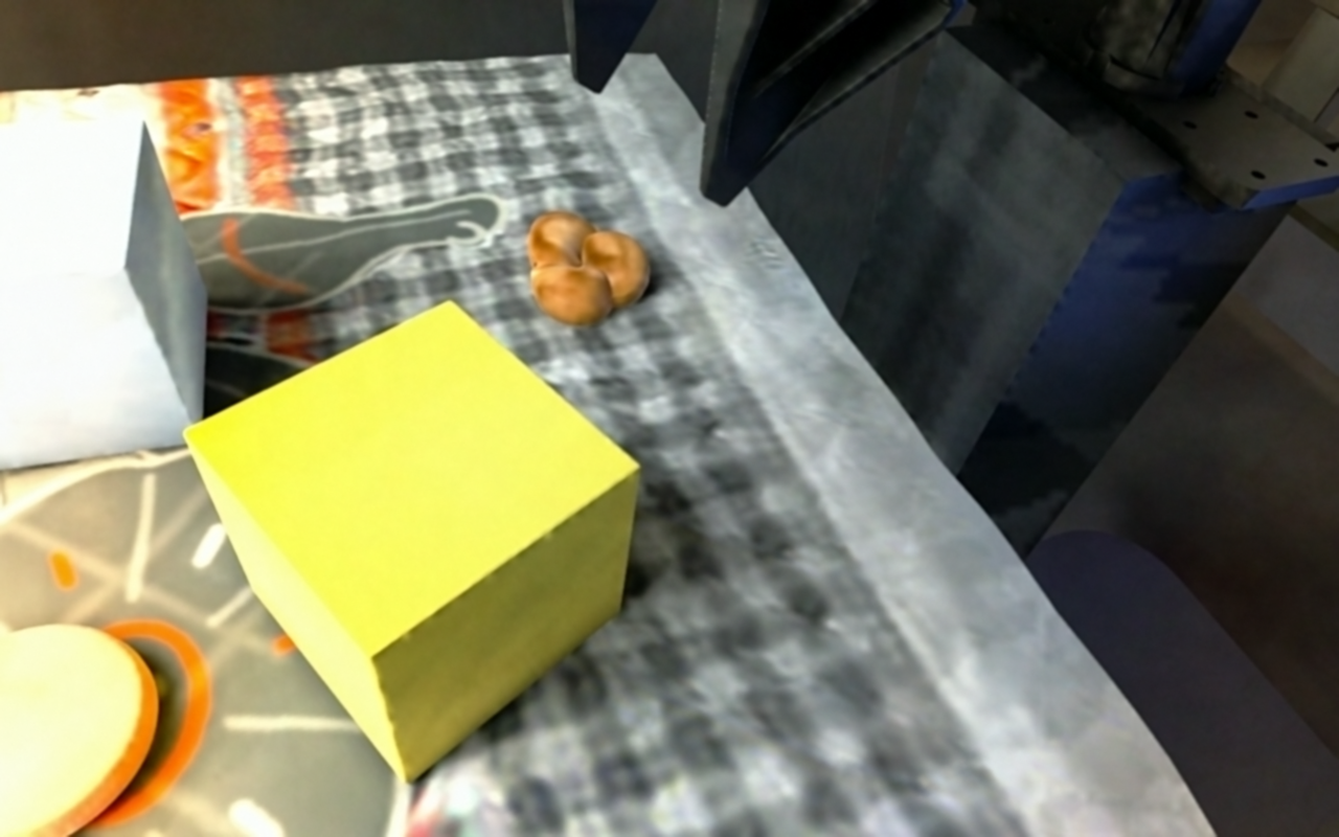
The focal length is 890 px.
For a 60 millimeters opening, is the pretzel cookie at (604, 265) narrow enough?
yes
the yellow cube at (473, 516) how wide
about 76 millimeters
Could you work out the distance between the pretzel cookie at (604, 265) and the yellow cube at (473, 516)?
about 144 millimeters
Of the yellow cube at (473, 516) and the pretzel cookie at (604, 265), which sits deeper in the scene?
the pretzel cookie
